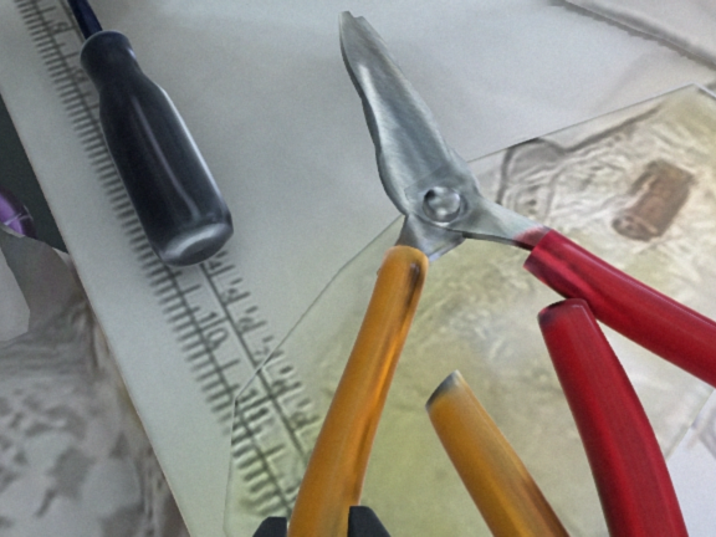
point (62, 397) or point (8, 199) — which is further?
point (8, 199)

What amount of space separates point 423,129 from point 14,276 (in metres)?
0.213

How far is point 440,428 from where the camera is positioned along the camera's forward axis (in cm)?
12.2

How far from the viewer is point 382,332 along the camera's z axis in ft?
0.414

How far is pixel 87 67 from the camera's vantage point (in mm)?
232

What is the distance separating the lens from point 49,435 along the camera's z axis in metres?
0.228

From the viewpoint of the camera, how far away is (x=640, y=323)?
0.425 feet

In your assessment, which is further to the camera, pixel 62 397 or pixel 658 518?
pixel 62 397

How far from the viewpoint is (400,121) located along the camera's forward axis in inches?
6.13

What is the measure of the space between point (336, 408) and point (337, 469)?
11mm

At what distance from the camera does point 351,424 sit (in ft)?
0.385

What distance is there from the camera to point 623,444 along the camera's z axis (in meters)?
0.117

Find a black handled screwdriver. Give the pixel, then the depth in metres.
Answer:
(156, 170), 0.203 metres

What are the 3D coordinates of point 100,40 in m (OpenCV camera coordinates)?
(-0.080, -0.070, 0.232)

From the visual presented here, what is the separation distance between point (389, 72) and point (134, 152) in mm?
82

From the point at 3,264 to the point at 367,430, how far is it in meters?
0.238

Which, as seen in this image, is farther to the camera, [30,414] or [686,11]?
[686,11]

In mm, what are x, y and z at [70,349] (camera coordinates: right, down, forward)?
(-97, 27, 253)
